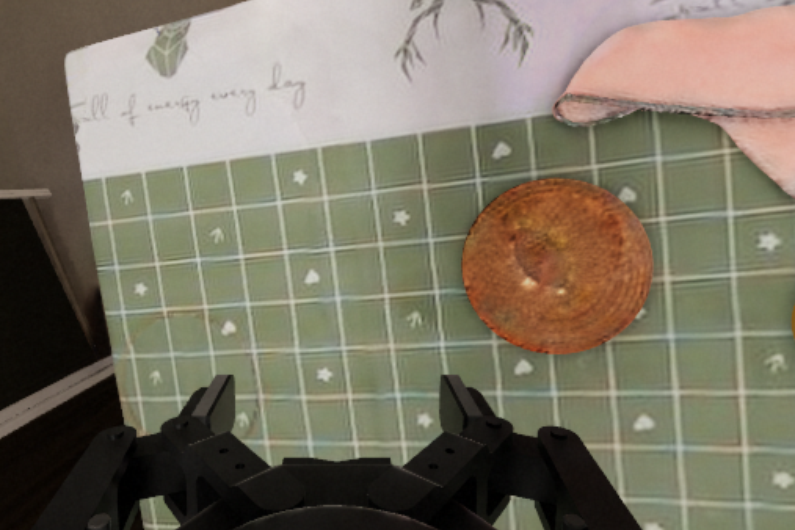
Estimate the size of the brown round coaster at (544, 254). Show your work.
Actual size ≈ 15.6 cm
Edges: (557, 177), (557, 354)
Size in pixels = 354 - 177 = 177 px
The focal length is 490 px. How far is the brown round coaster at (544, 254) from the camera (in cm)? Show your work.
Depth = focal length * actual size / size in pixels = 490 * 15.6 / 177 = 43.2 cm
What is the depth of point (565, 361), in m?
0.433
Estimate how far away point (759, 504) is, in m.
0.408
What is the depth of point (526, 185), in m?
0.420
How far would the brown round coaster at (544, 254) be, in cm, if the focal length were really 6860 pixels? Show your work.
Depth = focal length * actual size / size in pixels = 6860 * 15.6 / 177 = 604.6 cm
